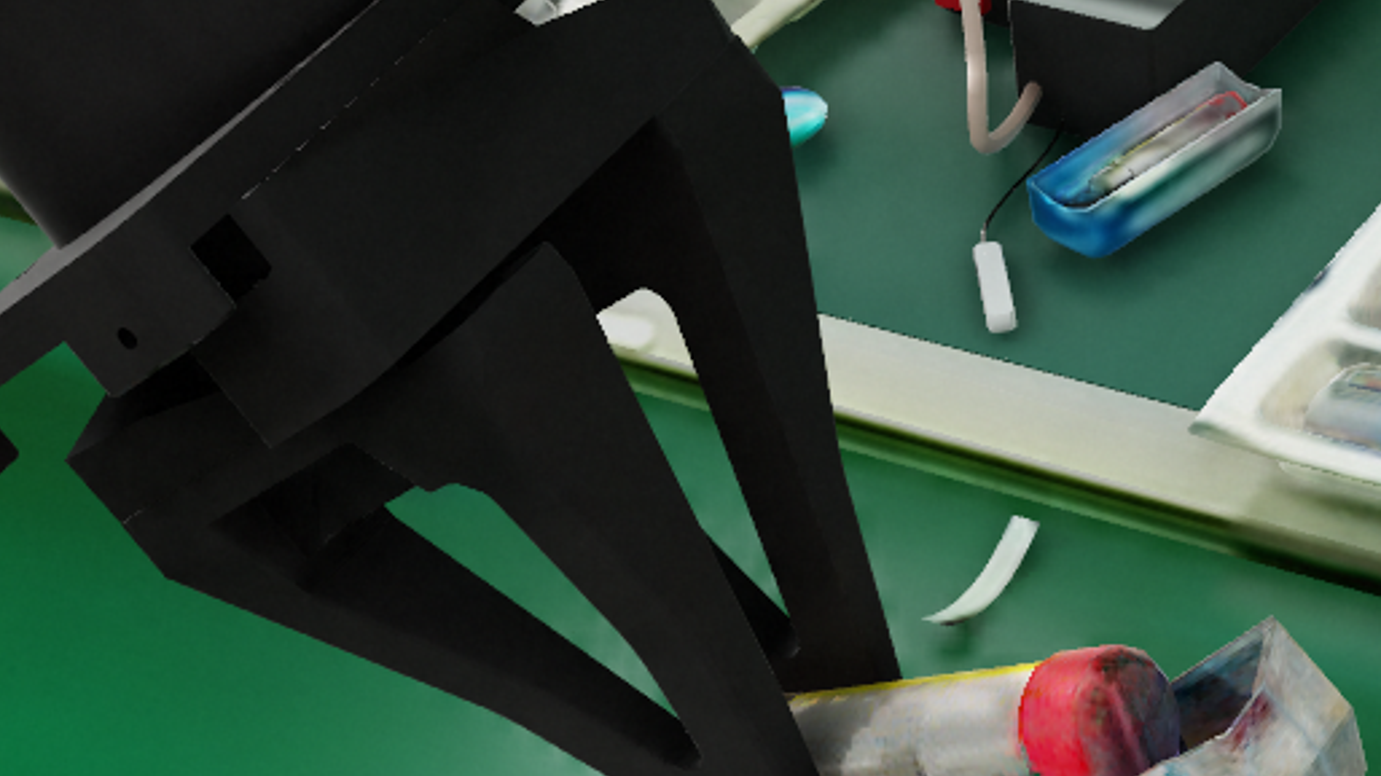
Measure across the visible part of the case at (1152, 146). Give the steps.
Physical size ~ 3.2 cm
Opposite edges: (1131, 113), (1187, 203)
Apparent size = sqrt((1187 - 1131)**2 + (203 - 113)**2) = 106 px
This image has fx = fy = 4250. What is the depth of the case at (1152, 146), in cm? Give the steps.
Distance from the camera = focal length * physical size / apparent size = 4250 * 3.2 / 106 = 128.3 cm
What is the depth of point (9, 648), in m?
1.169
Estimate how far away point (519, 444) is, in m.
0.430
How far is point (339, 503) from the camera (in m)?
0.462
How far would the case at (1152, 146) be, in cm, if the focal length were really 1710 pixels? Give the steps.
Distance from the camera = focal length * physical size / apparent size = 1710 * 3.2 / 106 = 51.6 cm
